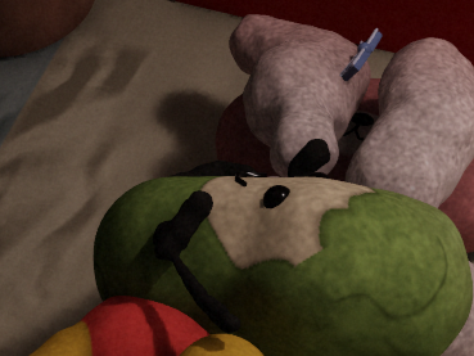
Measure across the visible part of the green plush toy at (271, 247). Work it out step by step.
Real span ≈ 13.3 cm
Opposite edges: (93, 247), (465, 247)
Span in the image = 465 - 93 = 372 px
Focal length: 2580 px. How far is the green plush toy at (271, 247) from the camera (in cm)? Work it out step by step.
Distance = focal length * real span / span in the image = 2580 * 13.3 / 372 = 92.2 cm
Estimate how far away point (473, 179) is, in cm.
101.8
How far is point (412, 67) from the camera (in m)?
0.994
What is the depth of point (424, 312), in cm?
89.7
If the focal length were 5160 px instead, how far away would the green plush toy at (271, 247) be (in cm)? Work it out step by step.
Distance = focal length * real span / span in the image = 5160 * 13.3 / 372 = 184.5 cm
